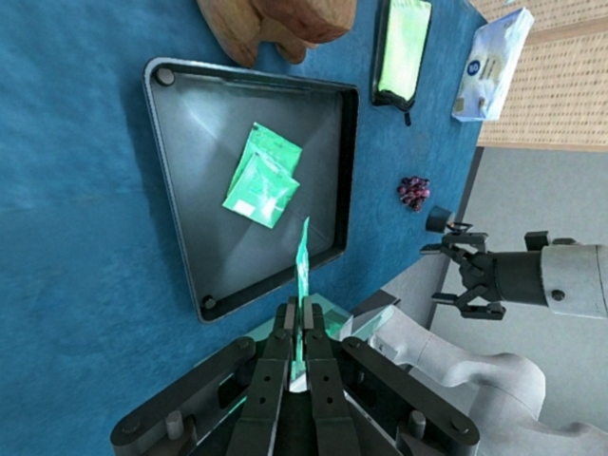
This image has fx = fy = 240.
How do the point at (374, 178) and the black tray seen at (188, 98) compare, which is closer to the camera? The black tray seen at (188, 98) is the nearer one.
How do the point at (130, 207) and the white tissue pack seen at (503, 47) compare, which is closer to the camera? The point at (130, 207) is the nearer one.
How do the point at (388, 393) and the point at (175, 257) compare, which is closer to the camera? The point at (388, 393) is the nearer one.
